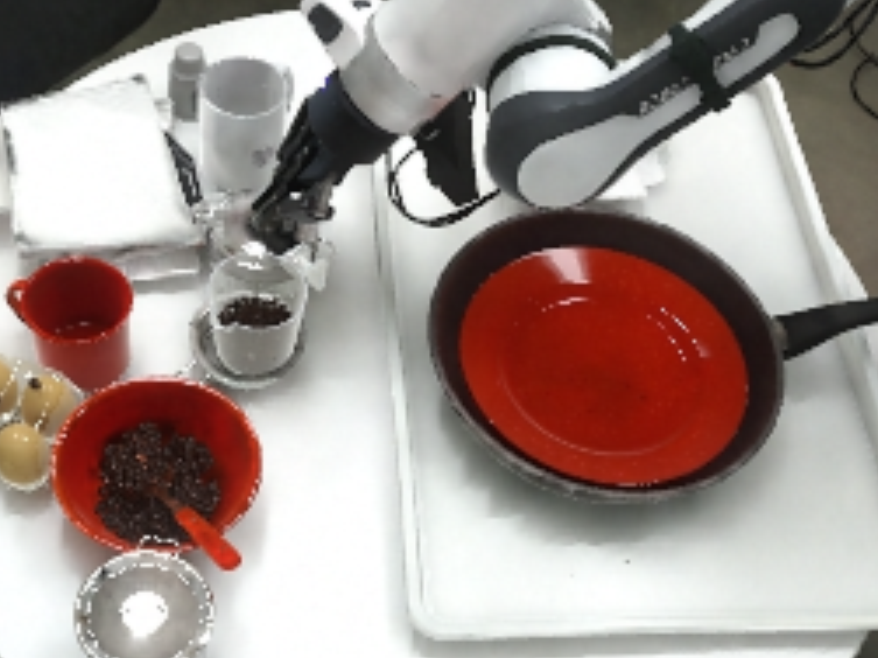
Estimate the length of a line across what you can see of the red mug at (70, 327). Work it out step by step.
Physical span ≈ 8.9 cm
Edge pixels: (35, 346), (132, 297)
Span in pixels = √((132 - 35)² + (346 - 297)²) = 109 px
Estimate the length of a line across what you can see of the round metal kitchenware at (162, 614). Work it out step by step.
Physical span ≈ 9.8 cm
Edge pixels: (73, 614), (212, 614)
Span in pixels = 212 - 73 = 139 px
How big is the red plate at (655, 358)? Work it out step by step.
Physical span ≈ 25.4 cm
Edge pixels: (462, 367), (744, 367)
Span in pixels = 744 - 462 = 282 px
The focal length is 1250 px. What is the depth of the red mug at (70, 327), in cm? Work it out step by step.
Depth = focal length × physical span / span in pixels = 1250 × 8.9 / 109 = 102.1 cm
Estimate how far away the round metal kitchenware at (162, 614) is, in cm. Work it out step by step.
Depth = focal length × physical span / span in pixels = 1250 × 9.8 / 139 = 88.1 cm
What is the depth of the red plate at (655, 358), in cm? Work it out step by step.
Depth = focal length × physical span / span in pixels = 1250 × 25.4 / 282 = 112.6 cm
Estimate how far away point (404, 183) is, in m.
1.23
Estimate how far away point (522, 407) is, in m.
1.08
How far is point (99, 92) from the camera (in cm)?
114.5
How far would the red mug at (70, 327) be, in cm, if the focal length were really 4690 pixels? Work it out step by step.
Depth = focal length × physical span / span in pixels = 4690 × 8.9 / 109 = 382.9 cm
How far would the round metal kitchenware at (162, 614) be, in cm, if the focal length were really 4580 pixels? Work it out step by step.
Depth = focal length × physical span / span in pixels = 4580 × 9.8 / 139 = 322.9 cm
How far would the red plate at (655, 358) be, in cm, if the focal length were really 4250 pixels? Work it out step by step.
Depth = focal length × physical span / span in pixels = 4250 × 25.4 / 282 = 382.8 cm
